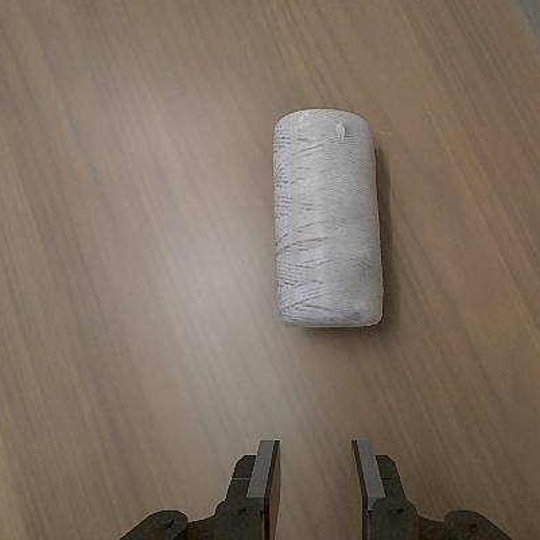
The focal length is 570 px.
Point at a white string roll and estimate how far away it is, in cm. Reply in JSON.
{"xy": [313, 142], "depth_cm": 25.2}
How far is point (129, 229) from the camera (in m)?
0.303
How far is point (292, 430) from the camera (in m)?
0.283
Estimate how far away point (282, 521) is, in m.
0.277
